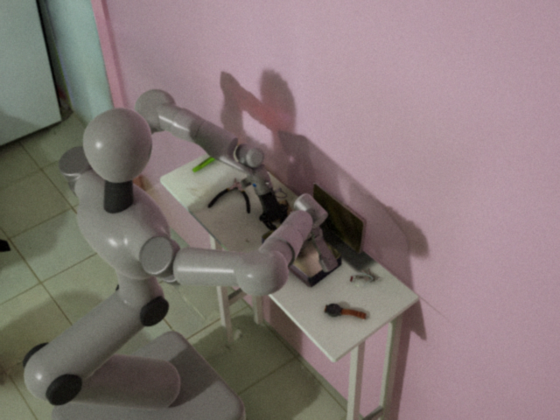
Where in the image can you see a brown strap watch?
(333,307)

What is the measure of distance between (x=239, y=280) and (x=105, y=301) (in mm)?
696

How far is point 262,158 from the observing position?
2.374m

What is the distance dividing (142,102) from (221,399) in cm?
113.4

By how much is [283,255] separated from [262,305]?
1.443 m

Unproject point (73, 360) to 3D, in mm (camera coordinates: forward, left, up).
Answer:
(2419, 608, -441)

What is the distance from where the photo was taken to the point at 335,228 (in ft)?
8.448

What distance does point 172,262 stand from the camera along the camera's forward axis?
2091 millimetres

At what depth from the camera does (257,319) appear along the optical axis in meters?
3.480

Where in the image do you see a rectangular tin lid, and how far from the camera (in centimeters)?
[342,220], 252.0 centimeters

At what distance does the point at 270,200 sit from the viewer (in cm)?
245.6

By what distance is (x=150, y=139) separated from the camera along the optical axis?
213.3 cm

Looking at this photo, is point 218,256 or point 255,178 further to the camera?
point 255,178

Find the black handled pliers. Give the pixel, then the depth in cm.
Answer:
(221, 193), 271.6 cm

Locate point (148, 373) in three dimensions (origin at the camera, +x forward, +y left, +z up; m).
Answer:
(2.744, 0.439, -0.544)

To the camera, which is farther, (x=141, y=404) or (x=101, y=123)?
(x=141, y=404)

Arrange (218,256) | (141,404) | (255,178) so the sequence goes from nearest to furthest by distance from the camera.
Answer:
1. (218,256)
2. (255,178)
3. (141,404)

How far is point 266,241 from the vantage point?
2.074 meters

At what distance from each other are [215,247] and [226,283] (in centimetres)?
94.9

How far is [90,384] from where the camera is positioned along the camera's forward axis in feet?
8.209
